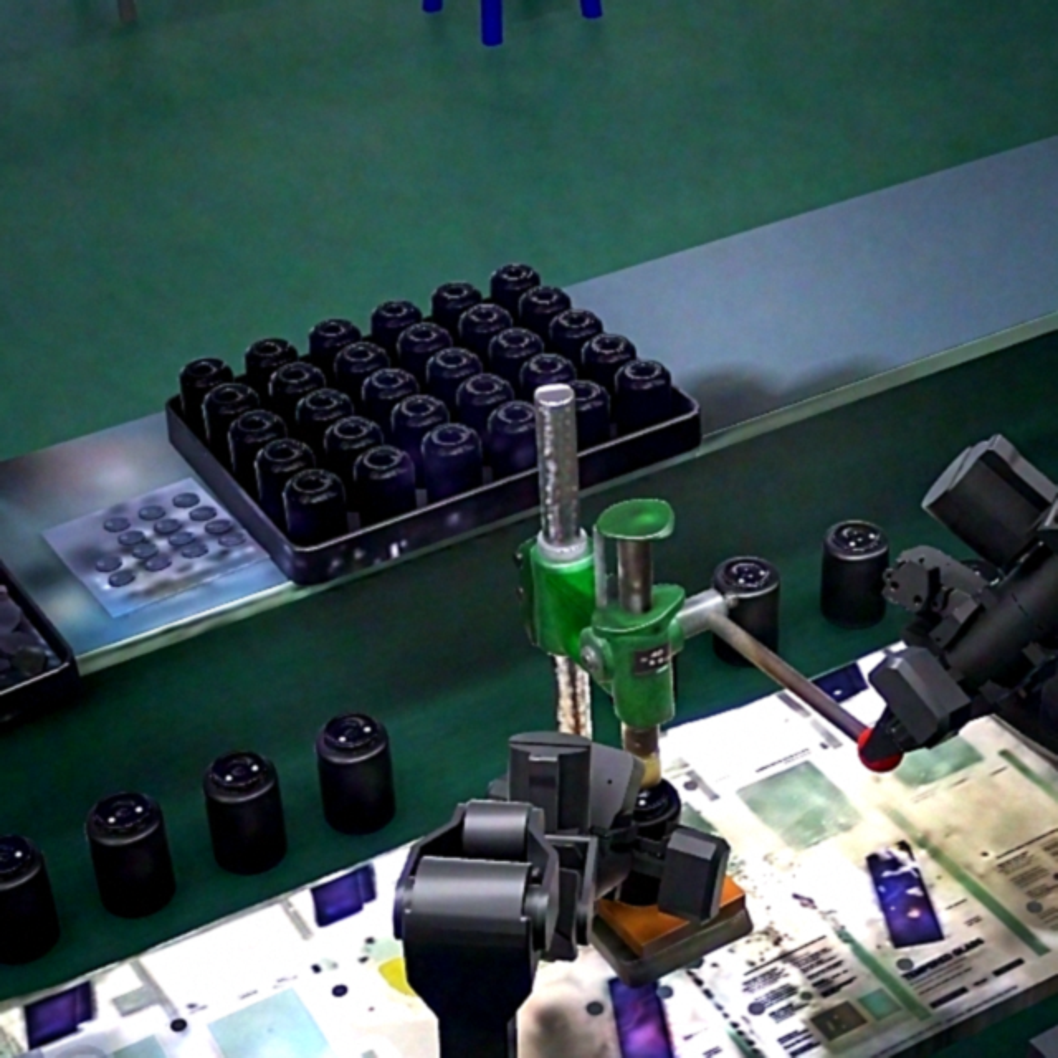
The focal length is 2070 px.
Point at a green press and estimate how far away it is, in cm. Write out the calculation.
Pixel: (619, 663)
Edge pixels: (537, 388), (639, 728)
Size in the image = sqrt((639 - 537)^2 + (728 - 388)^2) = 355 px
Real size ≈ 26.2 cm
Distance = focal length * real size / size in the image = 2070 * 26.2 / 355 = 152.8 cm
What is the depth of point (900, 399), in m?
2.323
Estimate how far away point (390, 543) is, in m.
2.061
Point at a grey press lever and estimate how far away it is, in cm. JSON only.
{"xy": [703, 612], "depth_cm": 155.4}
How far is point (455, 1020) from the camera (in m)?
1.127
